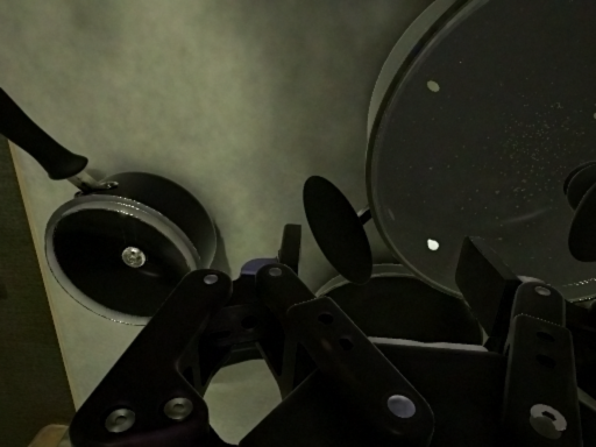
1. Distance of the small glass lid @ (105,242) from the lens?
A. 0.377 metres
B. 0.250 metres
A.
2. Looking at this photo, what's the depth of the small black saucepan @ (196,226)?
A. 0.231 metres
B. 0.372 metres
B.
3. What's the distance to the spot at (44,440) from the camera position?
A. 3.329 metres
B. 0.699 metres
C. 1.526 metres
C.
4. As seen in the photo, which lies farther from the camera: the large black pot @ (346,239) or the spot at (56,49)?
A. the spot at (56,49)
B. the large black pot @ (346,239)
A.
